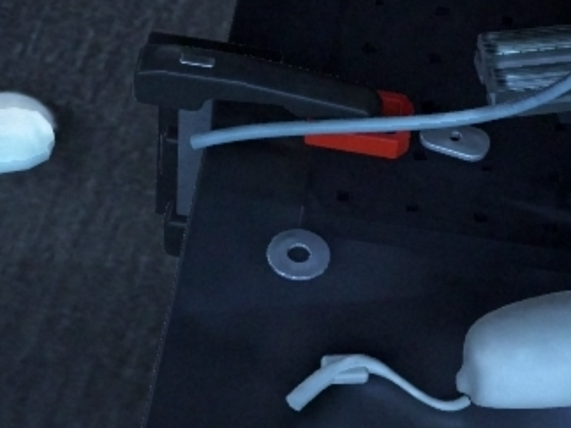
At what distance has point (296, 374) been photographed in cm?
88.4

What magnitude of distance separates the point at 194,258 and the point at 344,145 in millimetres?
70

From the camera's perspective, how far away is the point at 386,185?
0.927 m

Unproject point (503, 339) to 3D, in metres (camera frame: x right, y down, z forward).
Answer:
(0.074, 0.043, 0.861)

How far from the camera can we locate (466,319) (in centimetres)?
90.5

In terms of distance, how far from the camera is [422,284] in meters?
0.914

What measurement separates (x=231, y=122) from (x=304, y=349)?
0.361 feet

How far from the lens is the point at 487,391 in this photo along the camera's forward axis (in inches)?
33.98

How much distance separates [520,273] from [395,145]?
2.58 inches

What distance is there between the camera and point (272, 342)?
0.893 m

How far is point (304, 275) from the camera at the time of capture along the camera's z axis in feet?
2.984

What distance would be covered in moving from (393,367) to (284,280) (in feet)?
0.176

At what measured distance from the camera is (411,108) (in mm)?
934

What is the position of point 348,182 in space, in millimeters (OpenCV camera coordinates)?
(23, -12, 927)
